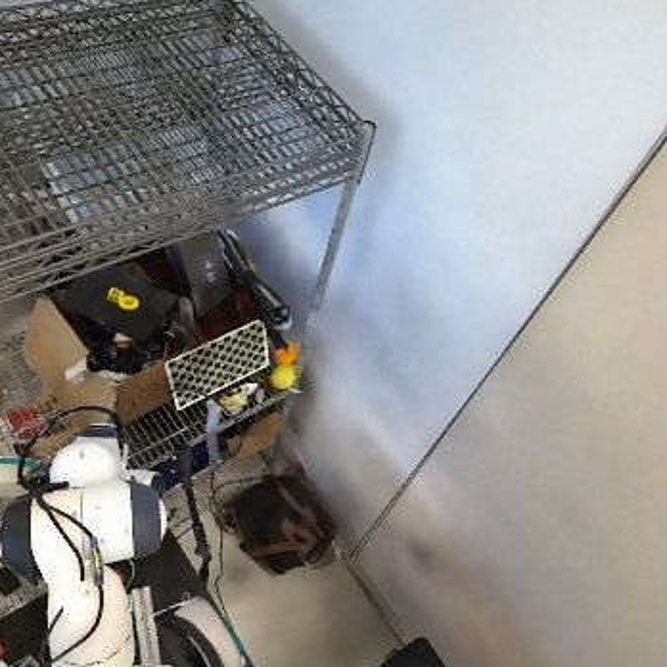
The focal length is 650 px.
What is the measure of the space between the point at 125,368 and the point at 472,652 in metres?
1.345

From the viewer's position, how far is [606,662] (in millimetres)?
1430

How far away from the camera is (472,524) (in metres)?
1.658

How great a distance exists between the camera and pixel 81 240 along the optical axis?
3.256 ft

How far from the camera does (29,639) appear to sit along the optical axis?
54.31 inches

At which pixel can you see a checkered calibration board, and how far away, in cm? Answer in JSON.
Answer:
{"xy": [207, 370], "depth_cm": 176.7}

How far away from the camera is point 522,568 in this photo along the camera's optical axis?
1.555 m

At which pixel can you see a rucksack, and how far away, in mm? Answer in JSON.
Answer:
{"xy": [294, 528], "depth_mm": 2221}

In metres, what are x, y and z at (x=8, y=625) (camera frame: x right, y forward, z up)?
(-0.702, 1.397, -0.635)

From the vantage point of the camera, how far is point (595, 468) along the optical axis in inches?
48.51

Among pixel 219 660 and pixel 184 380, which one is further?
pixel 184 380

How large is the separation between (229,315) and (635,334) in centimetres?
113.1

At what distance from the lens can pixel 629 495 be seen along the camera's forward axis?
118.6 centimetres

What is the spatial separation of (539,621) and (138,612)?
977 millimetres

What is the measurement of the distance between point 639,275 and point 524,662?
1232 millimetres

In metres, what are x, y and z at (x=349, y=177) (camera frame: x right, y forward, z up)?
(0.034, 1.305, 0.305)

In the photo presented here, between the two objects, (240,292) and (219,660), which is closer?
(219,660)

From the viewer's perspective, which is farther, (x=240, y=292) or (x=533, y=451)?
(x=240, y=292)

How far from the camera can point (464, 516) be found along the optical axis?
65.88 inches
